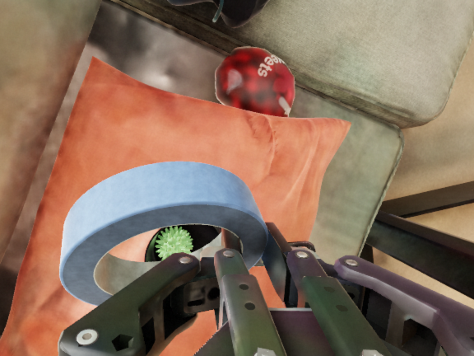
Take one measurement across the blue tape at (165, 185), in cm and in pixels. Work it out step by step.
Physical size ≈ 8.7 cm
Opposite edges: (61, 249), (256, 203)
Size in pixels = √((256 - 61)² + (249 - 203)²) = 200 px
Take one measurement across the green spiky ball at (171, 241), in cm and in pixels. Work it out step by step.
Physical size ≈ 3.6 cm
Opposite edges: (155, 246), (190, 237)
Size in pixels = √((190 - 155)² + (246 - 237)²) = 36 px
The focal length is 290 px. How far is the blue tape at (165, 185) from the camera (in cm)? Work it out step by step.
Depth = focal length · physical size / size in pixels = 290 · 8.7 / 200 = 12.6 cm
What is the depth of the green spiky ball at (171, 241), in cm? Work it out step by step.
Depth = focal length · physical size / size in pixels = 290 · 3.6 / 36 = 29.0 cm
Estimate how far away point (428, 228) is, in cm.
64.4
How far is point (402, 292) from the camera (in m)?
0.100
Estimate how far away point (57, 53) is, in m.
0.310
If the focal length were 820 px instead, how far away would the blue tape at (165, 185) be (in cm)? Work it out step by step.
Depth = focal length · physical size / size in pixels = 820 · 8.7 / 200 = 35.7 cm
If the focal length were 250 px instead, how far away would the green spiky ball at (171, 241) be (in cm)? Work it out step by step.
Depth = focal length · physical size / size in pixels = 250 · 3.6 / 36 = 25.0 cm
